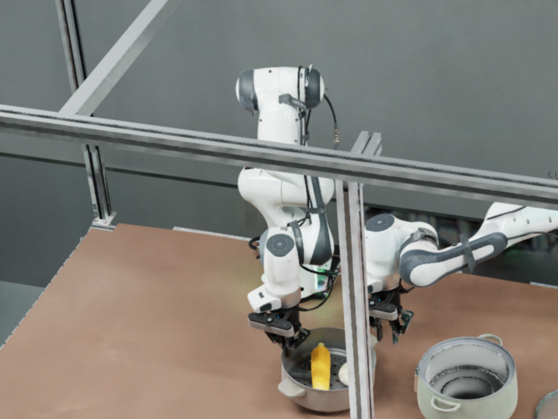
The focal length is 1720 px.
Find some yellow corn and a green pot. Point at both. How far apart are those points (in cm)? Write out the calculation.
Yellow corn: pixel (320, 351), depth ≈ 444.1 cm
Green pot: pixel (458, 389), depth ≈ 434.1 cm
Difference in the image plane ≈ 36.3 cm
Depth difference = 444.1 - 434.1 = 10.0 cm
Straight-line distance = √(difference in the image plane² + depth difference²) = √(36.3² + 10.0²) = 37.7 cm
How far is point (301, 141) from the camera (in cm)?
422.9
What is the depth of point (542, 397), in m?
4.381
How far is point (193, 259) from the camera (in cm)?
490.2
